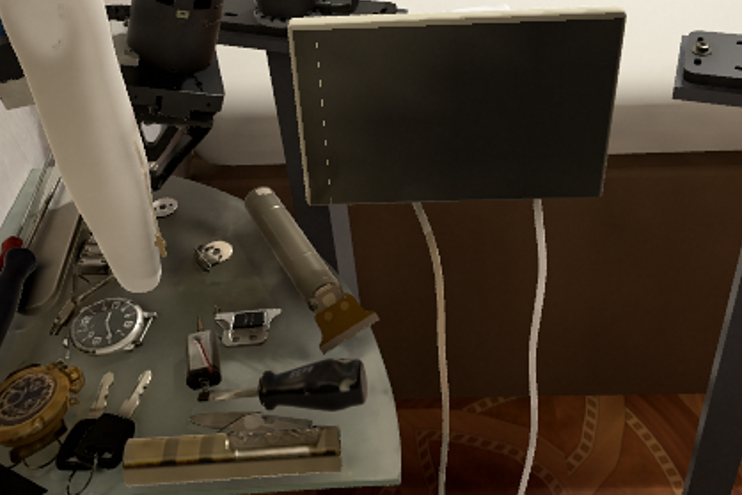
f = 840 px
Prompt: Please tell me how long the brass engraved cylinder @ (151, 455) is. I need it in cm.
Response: roughly 10.8 cm

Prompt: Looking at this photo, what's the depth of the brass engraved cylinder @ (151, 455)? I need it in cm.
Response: roughly 41.5 cm

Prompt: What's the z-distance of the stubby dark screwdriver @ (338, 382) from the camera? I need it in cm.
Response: roughly 44.2 cm

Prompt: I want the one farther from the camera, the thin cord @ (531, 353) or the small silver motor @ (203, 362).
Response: the small silver motor

